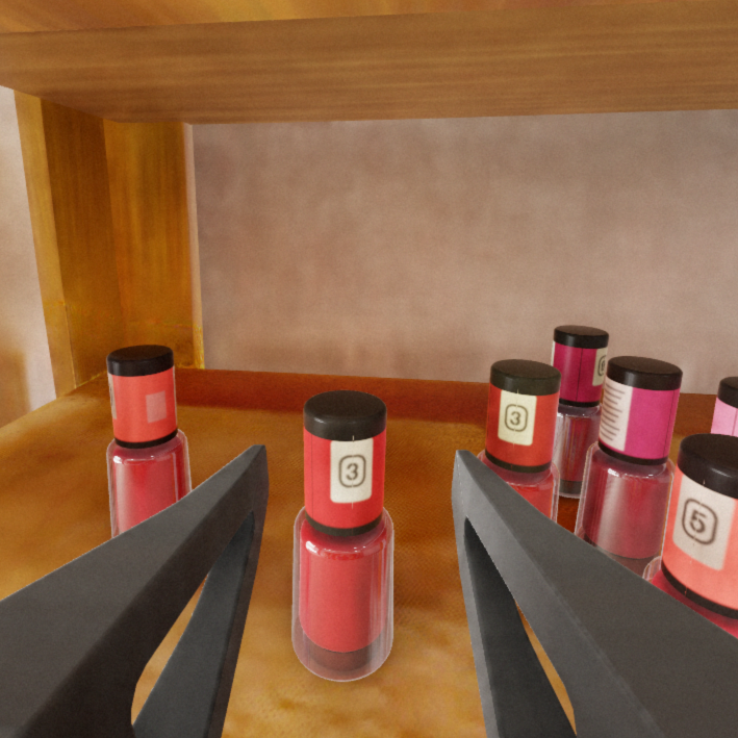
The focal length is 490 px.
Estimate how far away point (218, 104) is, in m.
0.32
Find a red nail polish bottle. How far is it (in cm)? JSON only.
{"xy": [340, 634], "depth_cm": 12.6}
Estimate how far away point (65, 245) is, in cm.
33.1
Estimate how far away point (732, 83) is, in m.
0.27
